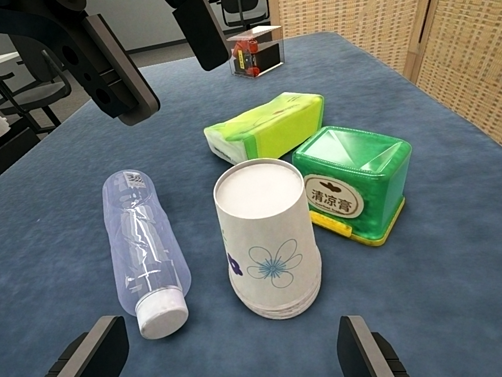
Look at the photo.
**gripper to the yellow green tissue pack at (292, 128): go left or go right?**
right

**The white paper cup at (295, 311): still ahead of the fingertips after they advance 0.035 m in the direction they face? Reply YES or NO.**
YES

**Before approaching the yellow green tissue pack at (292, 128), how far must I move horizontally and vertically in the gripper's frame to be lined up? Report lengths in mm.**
right 61 mm / up 64 mm

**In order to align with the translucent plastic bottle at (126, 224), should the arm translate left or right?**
left

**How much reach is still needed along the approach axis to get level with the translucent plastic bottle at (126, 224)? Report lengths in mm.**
108 mm

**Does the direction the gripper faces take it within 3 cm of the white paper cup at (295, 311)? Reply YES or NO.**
NO

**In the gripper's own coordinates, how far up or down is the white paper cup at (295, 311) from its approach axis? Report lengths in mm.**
down 52 mm

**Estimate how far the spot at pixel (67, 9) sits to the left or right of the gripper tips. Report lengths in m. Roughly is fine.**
left 0.05 m

